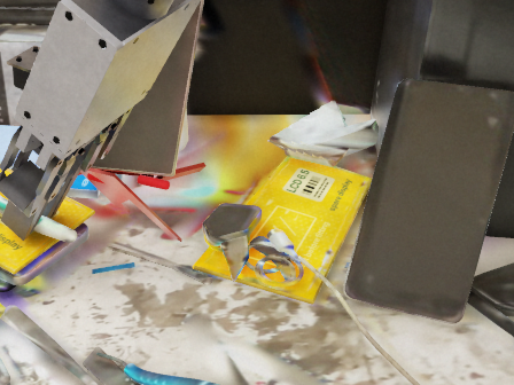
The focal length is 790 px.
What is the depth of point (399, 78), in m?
0.619
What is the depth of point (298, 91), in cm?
75.4
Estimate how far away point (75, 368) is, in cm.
49.6
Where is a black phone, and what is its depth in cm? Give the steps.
Position in the image: (406, 213)
Opposite edges: (400, 311), (461, 85)
Span in pixels = sqrt((461 - 400)**2 + (311 - 85)**2) = 234 px
Actual span ~ 16.0 cm
Depth = focal length * actual span / span in pixels = 790 * 16.0 / 234 = 54.0 cm
